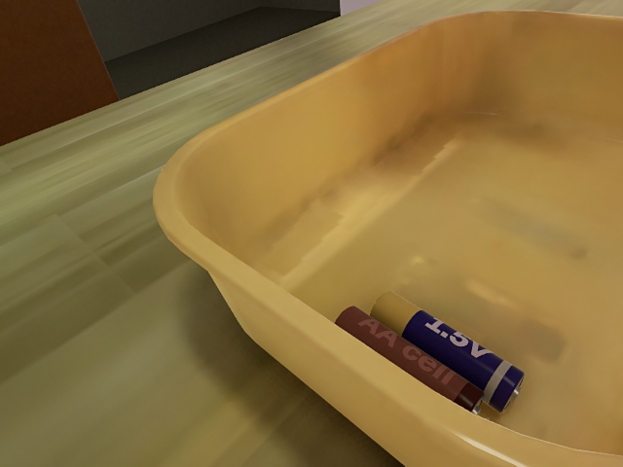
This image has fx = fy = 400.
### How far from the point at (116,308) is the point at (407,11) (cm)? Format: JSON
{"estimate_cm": 49.4}

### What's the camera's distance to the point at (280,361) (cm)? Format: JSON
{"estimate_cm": 13.4}

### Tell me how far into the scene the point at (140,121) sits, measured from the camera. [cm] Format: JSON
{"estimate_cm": 32.4}

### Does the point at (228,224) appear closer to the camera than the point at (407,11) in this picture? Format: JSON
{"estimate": true}

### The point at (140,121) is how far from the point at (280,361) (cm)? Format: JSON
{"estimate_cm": 26.3}

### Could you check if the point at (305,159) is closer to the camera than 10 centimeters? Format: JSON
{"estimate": false}

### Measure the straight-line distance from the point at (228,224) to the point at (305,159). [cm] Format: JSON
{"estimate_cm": 5.1}

